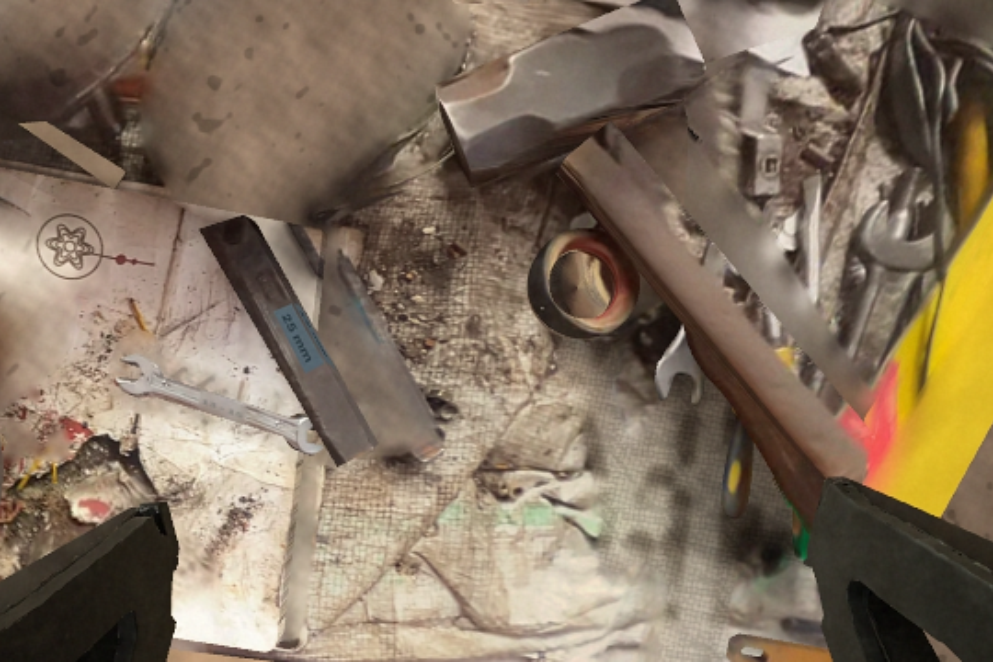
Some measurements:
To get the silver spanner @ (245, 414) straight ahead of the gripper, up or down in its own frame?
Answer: down
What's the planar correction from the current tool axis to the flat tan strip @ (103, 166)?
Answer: left by 8.0 in, down by 1.3 in
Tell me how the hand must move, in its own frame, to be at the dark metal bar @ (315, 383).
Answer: left by 3.1 in, down by 4.7 in, forward by 8.6 in
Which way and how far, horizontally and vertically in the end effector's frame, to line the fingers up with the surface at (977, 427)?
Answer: right by 7.5 in, down by 3.4 in
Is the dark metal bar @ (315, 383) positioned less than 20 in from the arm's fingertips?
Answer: yes
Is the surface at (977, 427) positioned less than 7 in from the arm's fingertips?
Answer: no
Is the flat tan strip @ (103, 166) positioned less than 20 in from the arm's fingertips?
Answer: yes
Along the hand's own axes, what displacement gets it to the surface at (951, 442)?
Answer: right by 7.4 in, down by 3.8 in, forward by 5.4 in
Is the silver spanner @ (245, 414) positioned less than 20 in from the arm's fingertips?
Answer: yes
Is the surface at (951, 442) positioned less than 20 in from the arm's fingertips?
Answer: yes
